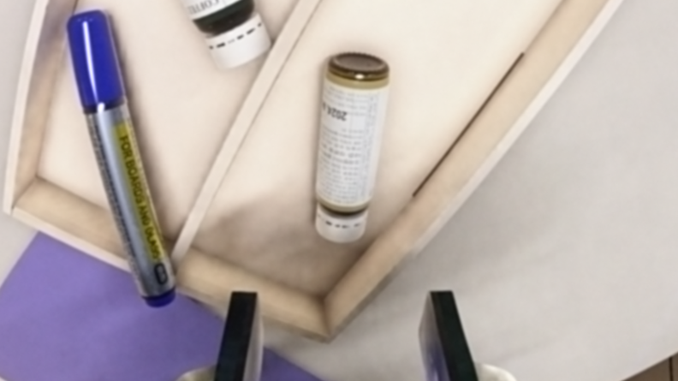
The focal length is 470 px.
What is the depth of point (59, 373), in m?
0.322
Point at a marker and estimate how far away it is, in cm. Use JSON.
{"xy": [143, 223], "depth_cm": 18.4}
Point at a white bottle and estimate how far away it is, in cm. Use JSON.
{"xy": [344, 111], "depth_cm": 16.6}
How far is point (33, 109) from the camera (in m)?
0.172
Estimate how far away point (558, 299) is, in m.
0.261
